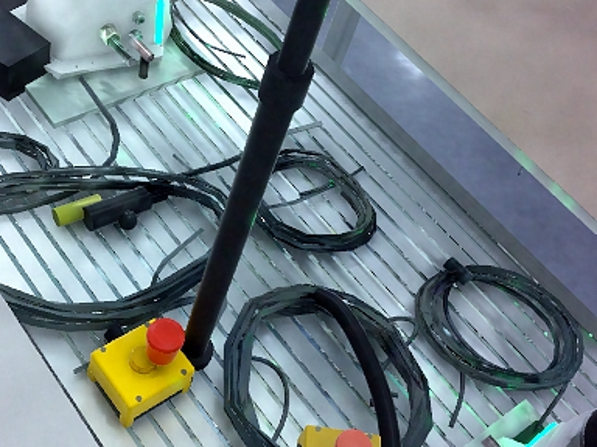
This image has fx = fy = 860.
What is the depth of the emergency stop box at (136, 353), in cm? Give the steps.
Real size: about 9.6 cm
Edge pixels: (118, 324), (165, 401)
Size in pixels = sqrt((165 - 118)^2 + (401 - 324)^2) = 90 px
Depth = focal length * real size / size in pixels = 860 * 9.6 / 90 = 91.7 cm
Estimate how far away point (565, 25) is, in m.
1.164
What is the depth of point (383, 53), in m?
2.502
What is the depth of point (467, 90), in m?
1.043
